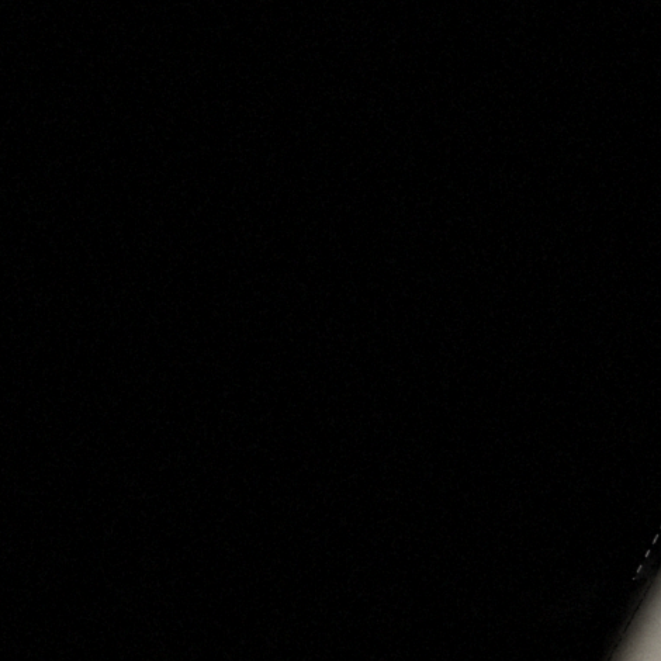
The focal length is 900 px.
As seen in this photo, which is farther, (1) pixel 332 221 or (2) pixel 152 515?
(2) pixel 152 515

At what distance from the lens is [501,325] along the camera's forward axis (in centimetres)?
205.5

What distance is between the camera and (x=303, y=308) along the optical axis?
1801 millimetres

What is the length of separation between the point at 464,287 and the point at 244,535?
0.756 meters

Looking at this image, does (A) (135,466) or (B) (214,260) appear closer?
(B) (214,260)

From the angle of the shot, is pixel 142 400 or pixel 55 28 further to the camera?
pixel 142 400

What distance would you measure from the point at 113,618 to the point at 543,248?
4.160ft

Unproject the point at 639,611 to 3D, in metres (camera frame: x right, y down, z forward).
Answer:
(0.985, 0.891, 3.034)

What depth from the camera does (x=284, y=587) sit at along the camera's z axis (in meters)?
2.258

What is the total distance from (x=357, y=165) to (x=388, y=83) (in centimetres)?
16.2

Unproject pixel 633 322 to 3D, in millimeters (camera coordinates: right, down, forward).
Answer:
(734, -22, 2234)

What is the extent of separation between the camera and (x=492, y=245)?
191.1 cm

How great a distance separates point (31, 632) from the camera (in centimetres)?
199.8

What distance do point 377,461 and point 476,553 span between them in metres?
0.539

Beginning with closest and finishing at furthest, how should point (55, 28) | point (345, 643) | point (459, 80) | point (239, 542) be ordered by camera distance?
point (55, 28)
point (459, 80)
point (239, 542)
point (345, 643)

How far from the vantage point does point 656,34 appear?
1.774 meters

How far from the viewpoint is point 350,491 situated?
2.162 metres

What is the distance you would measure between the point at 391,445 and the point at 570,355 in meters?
0.487

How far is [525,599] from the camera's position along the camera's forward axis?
8.944 ft

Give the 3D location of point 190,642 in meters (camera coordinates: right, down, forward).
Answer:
(-0.340, 0.747, 2.230)

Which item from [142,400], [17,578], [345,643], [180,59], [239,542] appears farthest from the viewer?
[345,643]

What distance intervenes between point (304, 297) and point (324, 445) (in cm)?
41.0

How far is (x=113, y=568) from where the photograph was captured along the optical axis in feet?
6.531
